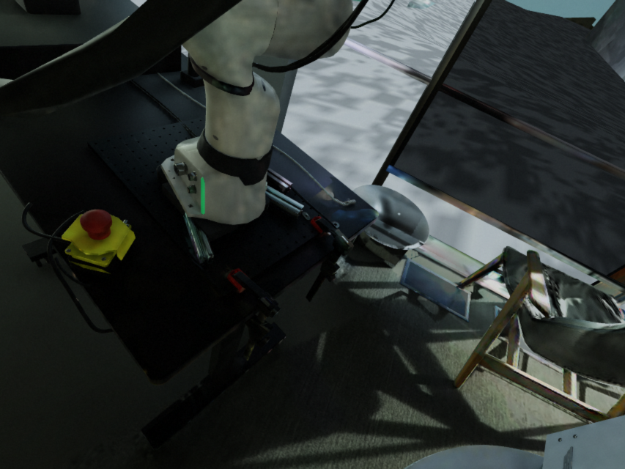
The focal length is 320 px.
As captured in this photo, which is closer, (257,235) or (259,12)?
(259,12)

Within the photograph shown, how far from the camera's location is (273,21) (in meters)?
0.37

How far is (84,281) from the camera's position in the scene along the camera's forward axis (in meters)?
0.48

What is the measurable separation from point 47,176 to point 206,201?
31.4 cm

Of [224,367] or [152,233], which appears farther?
[224,367]

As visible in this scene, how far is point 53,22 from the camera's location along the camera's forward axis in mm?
769

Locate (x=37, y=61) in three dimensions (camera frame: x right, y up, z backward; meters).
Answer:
(-0.617, 0.387, -0.705)

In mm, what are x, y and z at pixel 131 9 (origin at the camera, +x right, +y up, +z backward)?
(-543, 672, -947)

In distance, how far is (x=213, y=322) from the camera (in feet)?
1.65

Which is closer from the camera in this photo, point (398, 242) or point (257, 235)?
point (257, 235)

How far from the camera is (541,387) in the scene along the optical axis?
1.50 meters

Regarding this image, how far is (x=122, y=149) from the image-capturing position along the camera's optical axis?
0.67 metres

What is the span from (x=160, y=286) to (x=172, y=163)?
0.26 metres

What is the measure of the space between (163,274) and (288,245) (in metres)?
0.23

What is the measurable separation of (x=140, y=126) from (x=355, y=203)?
21.81 inches

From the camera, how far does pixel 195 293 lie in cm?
52.6

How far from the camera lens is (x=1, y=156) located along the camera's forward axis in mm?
582
